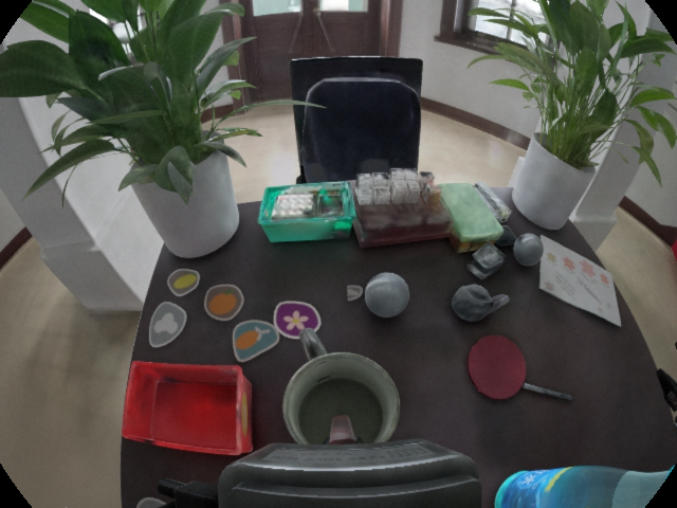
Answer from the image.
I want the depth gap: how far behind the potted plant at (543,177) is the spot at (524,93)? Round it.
The additional distance from the camera to the spot at (524,93), beyond the potted plant at (543,177), is 0.06 metres.
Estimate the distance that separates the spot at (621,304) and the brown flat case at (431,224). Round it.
A straight line from the spot at (621,304) to the brown flat case at (431,224) would be 0.46 metres long.
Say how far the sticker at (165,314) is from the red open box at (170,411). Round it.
The Euclidean distance from the sticker at (165,314) to the red open box at (170,411) measures 0.15 metres.
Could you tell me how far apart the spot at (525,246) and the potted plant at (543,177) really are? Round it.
Going straight from the spot at (525,246) to the potted plant at (543,177) covers 0.17 metres.
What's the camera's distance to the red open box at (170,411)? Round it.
In camera coordinates, the red open box at (170,411) has a depth of 0.25 metres.
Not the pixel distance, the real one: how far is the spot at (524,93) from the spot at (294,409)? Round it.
Going straight from the spot at (524,93) to the spot at (294,409) covers 0.77 metres.
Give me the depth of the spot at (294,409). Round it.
The spot at (294,409) lies at roughly 0.24 metres from the camera.
